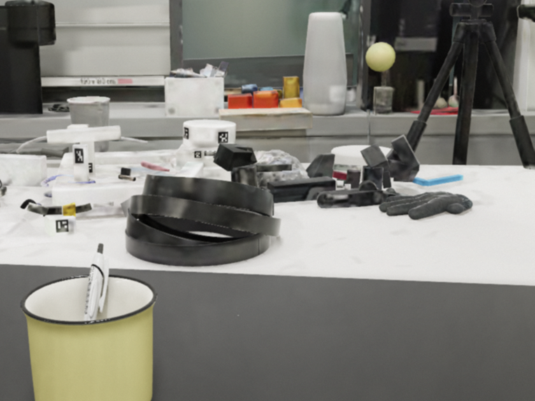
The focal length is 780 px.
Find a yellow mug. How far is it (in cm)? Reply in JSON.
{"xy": [74, 351], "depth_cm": 51.8}
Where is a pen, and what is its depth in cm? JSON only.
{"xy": [93, 288], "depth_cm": 58.3}
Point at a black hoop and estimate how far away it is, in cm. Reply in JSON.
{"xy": [141, 200], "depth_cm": 102.6}
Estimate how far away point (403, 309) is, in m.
0.77
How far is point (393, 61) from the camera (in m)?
1.96
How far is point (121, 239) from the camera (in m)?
1.10
